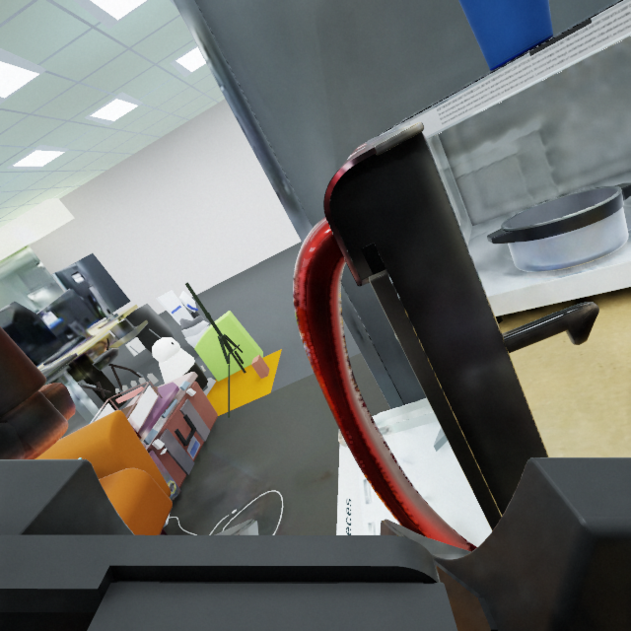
[request] For alignment with the translucent pot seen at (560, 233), is a left correction of the hand required? (Y/N)
[reply] N
[request] does point (500, 285) fall within 200 millimetres of gripper tips
(Y/N)
[reply] N
[request] Up or down, going by the wrist camera, to point the end effector at the translucent pot?
[reply] up
[request] What left-right shift would put the TCP in line with point (411, 358)? Measure in mm. Spell it out.
[reply] right: twenty-nine millimetres
[request] Give the along-axis distance from the fingertip plane to the translucent pot. Measure in mm. Spell it out.
[reply] three hundred twenty-seven millimetres
[request] Please estimate how far point (411, 358) lies ahead of the gripper tips along its pointing axis. Measure in mm. Spell it out.
[reply] six millimetres
